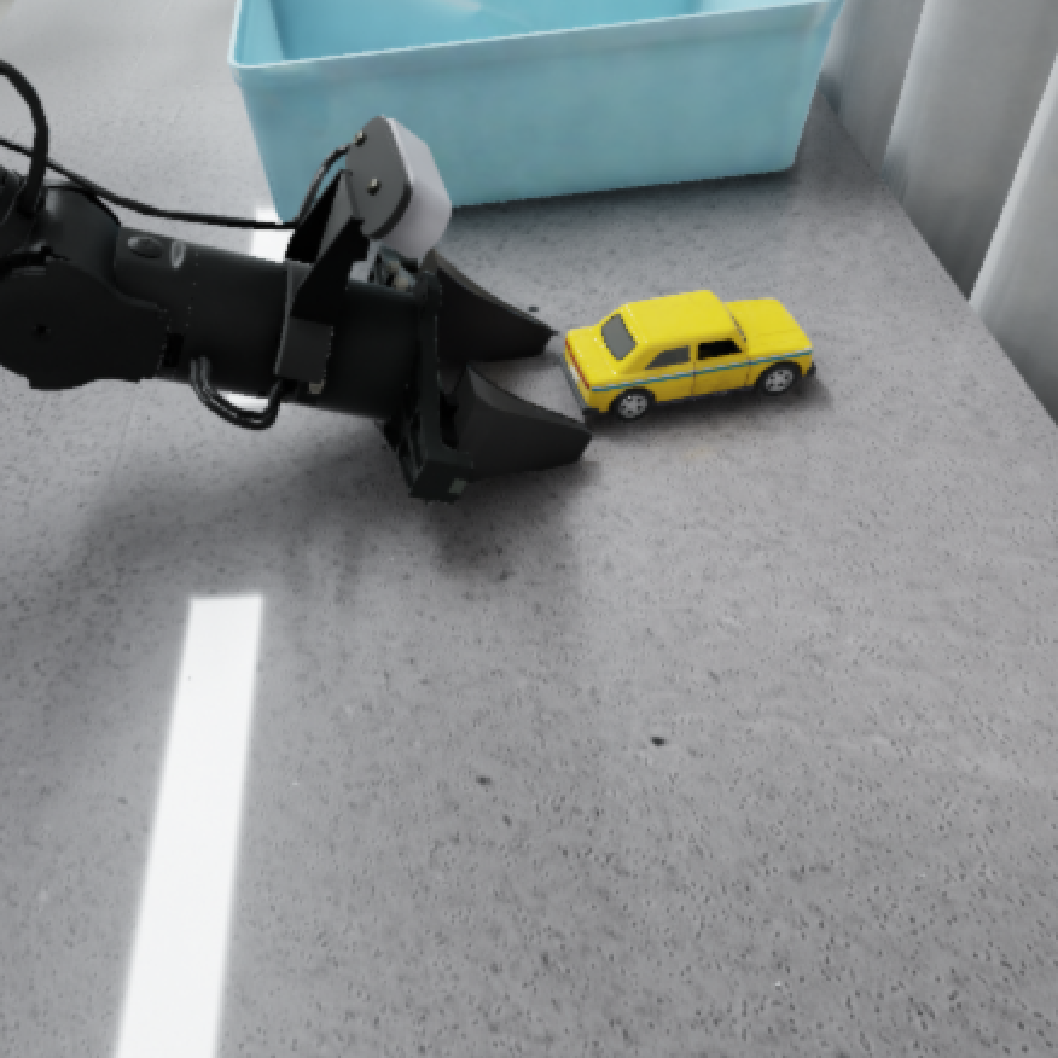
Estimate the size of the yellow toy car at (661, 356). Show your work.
Actual size ≈ 10.5 cm
Edges: (563, 374), (804, 330)
Apparent size = √((804 − 563)² + (374 − 330)²) = 245 px
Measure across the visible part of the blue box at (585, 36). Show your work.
Actual size ≈ 30.9 cm
Edges: (232, 76), (842, 8)
Apparent size = √((842 − 232)² + (76 − 8)²) = 614 px
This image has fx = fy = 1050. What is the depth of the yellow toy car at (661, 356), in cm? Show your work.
Depth = focal length × actual size / apparent size = 1050 × 10.5 / 245 = 45.0 cm
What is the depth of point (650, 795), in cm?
33.7
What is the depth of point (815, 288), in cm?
52.1
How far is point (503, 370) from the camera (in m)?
0.500
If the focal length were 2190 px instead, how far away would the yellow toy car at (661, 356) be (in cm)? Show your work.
Depth = focal length × actual size / apparent size = 2190 × 10.5 / 245 = 93.9 cm
